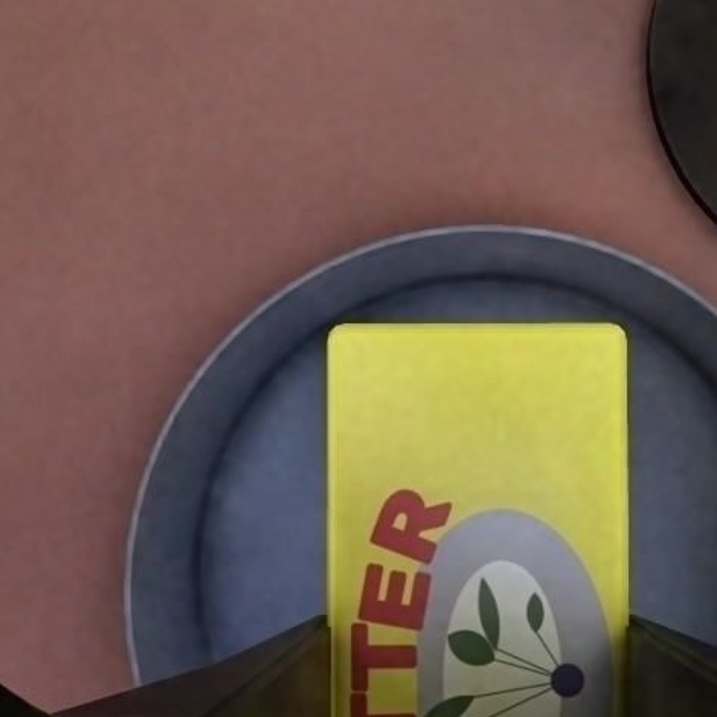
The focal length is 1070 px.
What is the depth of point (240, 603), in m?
0.207
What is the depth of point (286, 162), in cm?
22.2
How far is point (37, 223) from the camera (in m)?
0.222
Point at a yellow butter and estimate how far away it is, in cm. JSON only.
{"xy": [467, 673], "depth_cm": 12.1}
